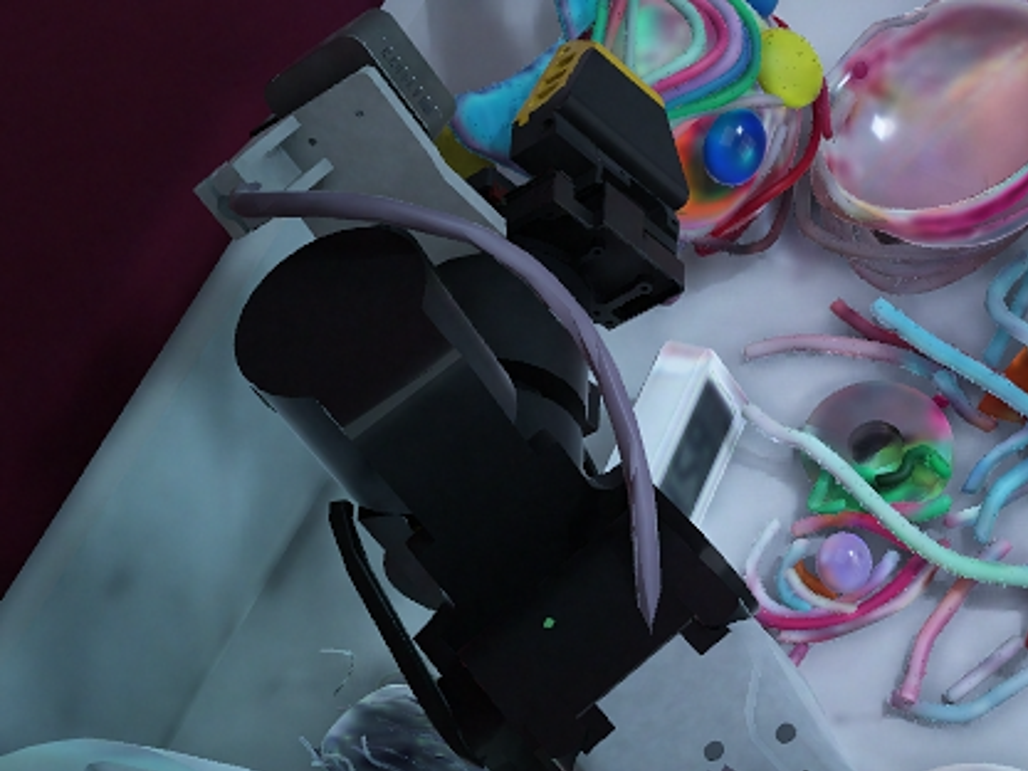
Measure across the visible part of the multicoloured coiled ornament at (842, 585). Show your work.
Actual size ~ 4.3 cm
Opposite edges: (835, 514), (848, 632)
Size in pixels = sqrt((848 - 835)**2 + (632 - 514)**2) = 119 px
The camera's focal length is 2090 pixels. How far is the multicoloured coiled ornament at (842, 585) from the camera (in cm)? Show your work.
Distance from the camera = focal length * actual size / size in pixels = 2090 * 4.3 / 119 = 75.5 cm
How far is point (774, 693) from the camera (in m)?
0.522
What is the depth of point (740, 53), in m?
0.746
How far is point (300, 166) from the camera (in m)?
0.633
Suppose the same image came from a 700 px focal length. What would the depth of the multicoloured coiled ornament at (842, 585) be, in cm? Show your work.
Distance from the camera = focal length * actual size / size in pixels = 700 * 4.3 / 119 = 25.3 cm
